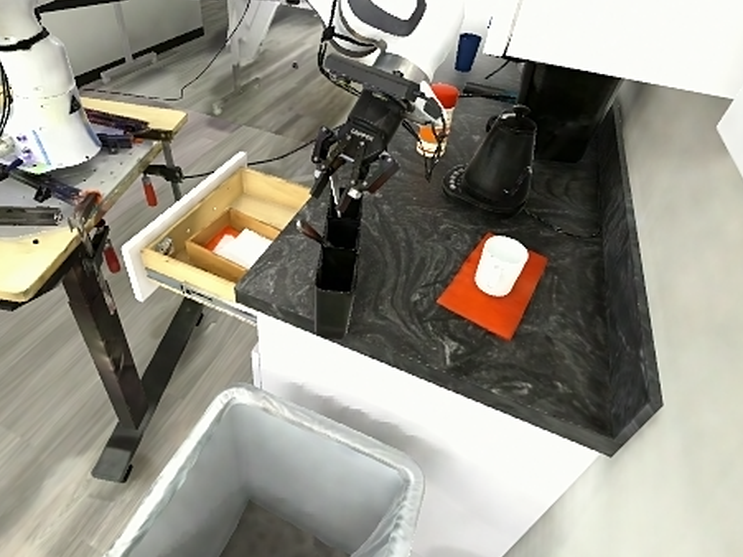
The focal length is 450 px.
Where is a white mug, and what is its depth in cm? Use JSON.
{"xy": [498, 254], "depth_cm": 82.2}
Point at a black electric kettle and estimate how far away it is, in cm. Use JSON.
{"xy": [501, 168], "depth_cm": 92.2}
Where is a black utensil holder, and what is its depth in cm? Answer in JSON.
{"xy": [338, 266], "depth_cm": 73.7}
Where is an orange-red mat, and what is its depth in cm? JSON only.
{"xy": [511, 307], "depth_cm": 78.1}
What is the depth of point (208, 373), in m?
1.602
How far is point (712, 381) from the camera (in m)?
0.470
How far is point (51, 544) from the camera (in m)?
1.188
